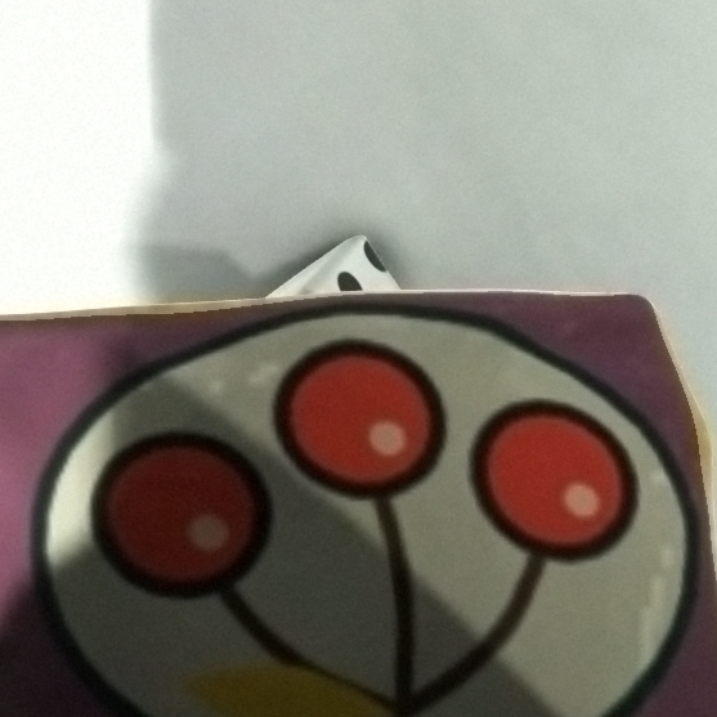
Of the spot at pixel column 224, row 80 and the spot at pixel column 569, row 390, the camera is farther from the spot at pixel column 224, row 80.
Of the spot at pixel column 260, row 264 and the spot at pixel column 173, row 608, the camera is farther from the spot at pixel column 260, row 264.
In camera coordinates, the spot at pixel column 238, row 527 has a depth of 4.5 inches.
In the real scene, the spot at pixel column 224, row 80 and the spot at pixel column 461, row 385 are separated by 7.5 inches, point to point.
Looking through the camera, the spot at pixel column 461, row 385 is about 4.8 inches away.
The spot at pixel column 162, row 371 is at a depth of 4.8 inches.
